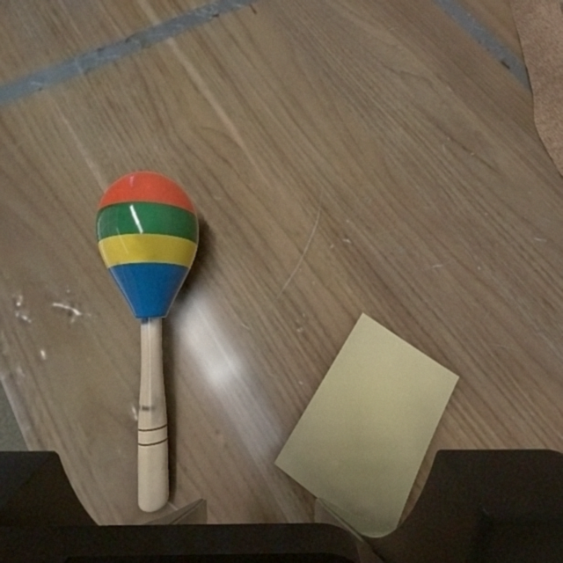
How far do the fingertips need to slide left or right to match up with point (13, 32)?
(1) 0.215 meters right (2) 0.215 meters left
2
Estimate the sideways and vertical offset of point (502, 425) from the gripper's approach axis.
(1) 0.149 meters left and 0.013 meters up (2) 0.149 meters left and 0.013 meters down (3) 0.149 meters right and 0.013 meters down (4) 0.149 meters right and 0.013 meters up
3
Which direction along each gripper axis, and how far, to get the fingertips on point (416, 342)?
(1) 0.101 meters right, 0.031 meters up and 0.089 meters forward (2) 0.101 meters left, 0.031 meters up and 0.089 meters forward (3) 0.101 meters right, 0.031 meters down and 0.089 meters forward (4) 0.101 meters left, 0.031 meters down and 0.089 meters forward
1
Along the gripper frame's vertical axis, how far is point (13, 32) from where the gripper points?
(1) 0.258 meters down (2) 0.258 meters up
2
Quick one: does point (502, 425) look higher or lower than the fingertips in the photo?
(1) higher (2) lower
1
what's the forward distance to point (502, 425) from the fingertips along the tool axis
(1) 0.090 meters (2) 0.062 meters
2
